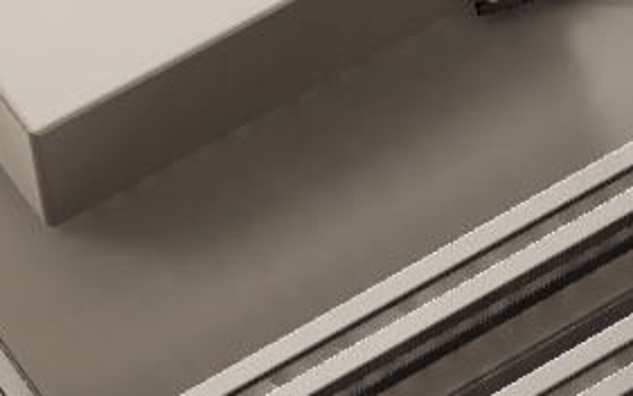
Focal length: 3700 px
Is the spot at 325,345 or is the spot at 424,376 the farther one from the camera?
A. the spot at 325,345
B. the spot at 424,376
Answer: B. the spot at 424,376
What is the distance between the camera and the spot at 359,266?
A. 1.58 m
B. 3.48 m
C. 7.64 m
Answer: A. 1.58 m
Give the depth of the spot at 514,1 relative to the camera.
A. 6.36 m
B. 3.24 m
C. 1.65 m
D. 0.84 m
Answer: C. 1.65 m
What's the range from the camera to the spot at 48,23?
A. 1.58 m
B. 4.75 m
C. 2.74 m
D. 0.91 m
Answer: A. 1.58 m
